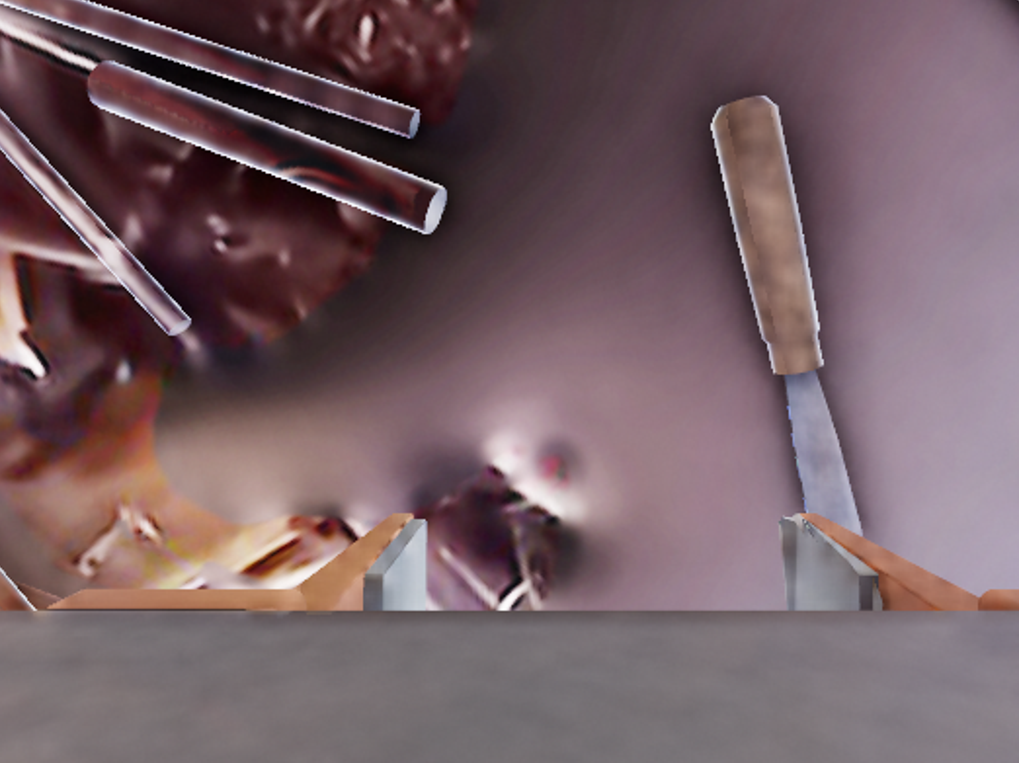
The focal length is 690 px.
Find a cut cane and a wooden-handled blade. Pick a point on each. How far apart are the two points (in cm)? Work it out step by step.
Cut cane: pixel (319, 170), depth ≈ 32.4 cm
Wooden-handled blade: pixel (795, 307), depth ≈ 29.7 cm
Offset across the image ≈ 22.3 cm
Depth offset = 32.4 - 29.7 = 2.7 cm
Straight-line distance = √(offset across the image² + depth offset²) = √(22.3² + 2.7²) = 22.5 cm
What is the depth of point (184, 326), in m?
0.359
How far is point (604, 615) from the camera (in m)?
0.065
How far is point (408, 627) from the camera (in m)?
0.062
